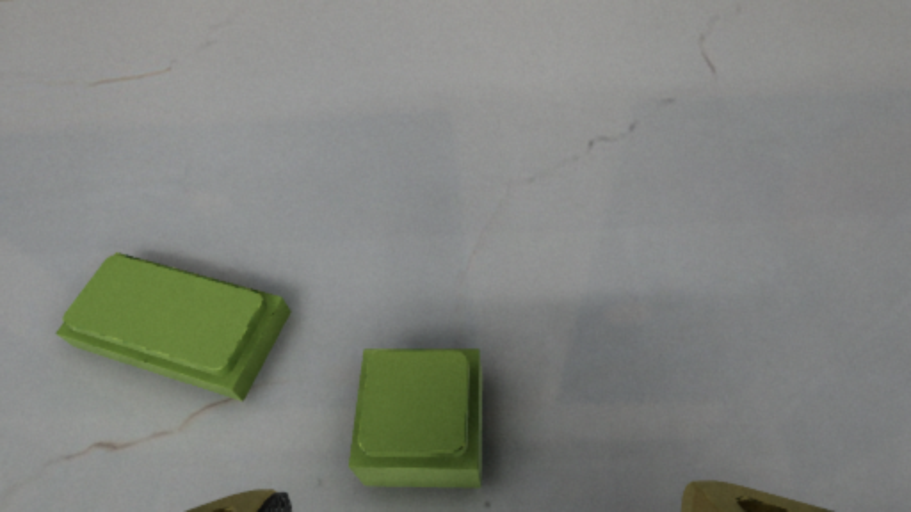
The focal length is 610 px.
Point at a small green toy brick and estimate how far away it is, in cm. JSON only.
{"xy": [427, 425], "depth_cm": 14.8}
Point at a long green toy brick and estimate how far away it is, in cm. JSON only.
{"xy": [196, 331], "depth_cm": 17.9}
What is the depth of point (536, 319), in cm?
18.9
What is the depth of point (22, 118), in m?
0.262
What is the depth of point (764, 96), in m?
0.234
